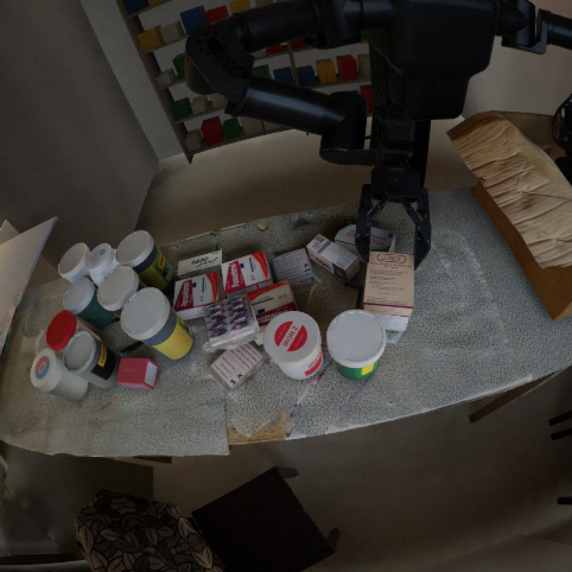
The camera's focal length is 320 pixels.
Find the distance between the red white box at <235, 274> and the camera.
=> about 588 mm
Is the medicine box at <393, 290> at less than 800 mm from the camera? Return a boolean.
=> true
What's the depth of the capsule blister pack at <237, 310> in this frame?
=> about 533 mm
